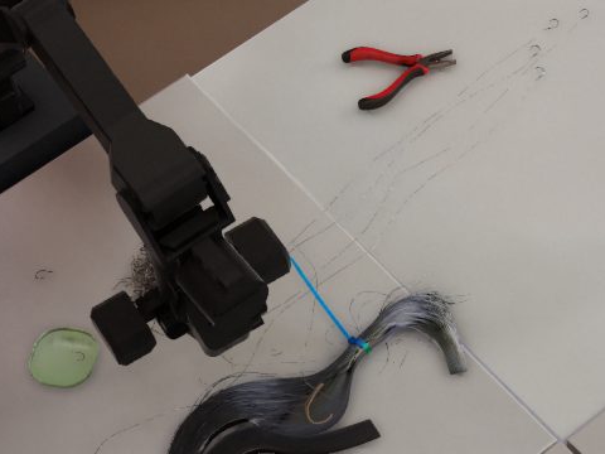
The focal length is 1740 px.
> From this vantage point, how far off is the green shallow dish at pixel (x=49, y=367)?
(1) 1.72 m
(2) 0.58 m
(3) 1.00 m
(1) 1.72 m
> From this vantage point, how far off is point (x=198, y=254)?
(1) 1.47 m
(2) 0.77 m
(1) 1.47 m
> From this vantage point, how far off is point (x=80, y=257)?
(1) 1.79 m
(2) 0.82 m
(1) 1.79 m
